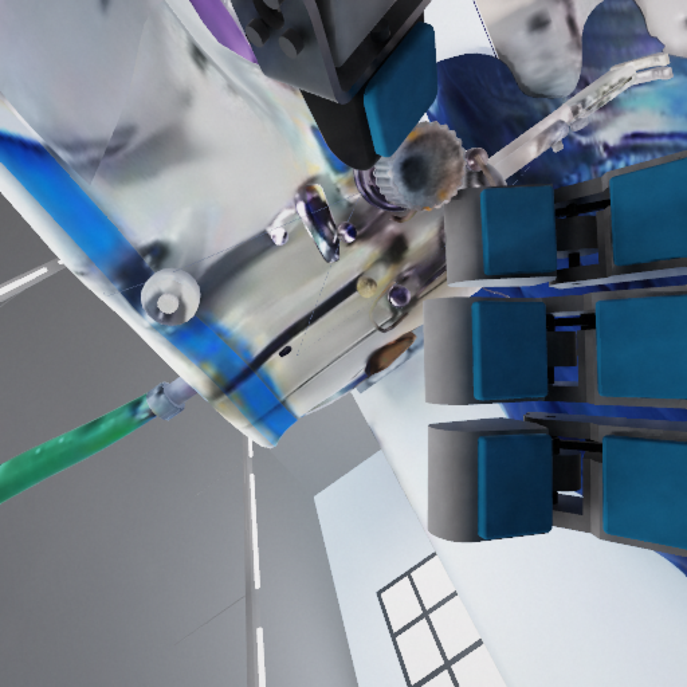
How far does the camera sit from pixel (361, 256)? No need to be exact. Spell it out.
six inches
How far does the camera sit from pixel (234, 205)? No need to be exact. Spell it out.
five inches
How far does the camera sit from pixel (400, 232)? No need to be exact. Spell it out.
six inches
